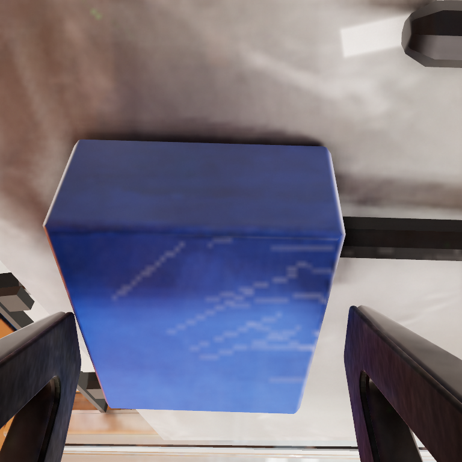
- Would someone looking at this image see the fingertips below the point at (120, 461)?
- No.
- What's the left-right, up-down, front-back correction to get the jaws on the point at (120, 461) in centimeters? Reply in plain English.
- Your fingertips get to the point at (120, 461) if you move the hand 4.5 centimeters left, 12.4 centimeters down and 7.1 centimeters forward.
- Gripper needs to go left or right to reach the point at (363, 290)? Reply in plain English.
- Relative to the end effector, the point at (363, 290) falls on the right.
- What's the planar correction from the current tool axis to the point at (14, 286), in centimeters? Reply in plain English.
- The sideways and vertical offset from the gripper's axis to the point at (14, 286) is 6.7 centimeters left and 2.4 centimeters down.
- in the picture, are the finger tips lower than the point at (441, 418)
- No.
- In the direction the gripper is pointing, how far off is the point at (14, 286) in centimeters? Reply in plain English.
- The axial distance from the jaws to the point at (14, 286) is 5.7 centimeters.
